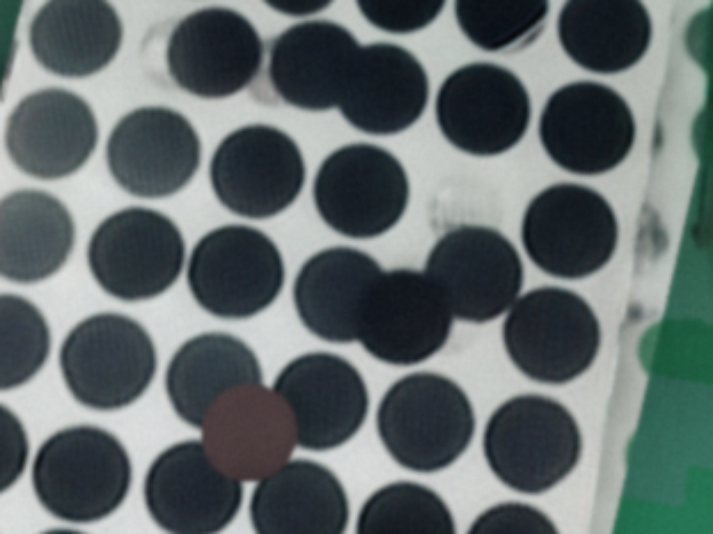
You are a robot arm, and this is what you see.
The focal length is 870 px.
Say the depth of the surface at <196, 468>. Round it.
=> It's about 16 cm away.
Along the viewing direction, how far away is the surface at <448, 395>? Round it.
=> It's about 16 cm away.
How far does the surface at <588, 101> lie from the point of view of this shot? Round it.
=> 16 cm from the camera.
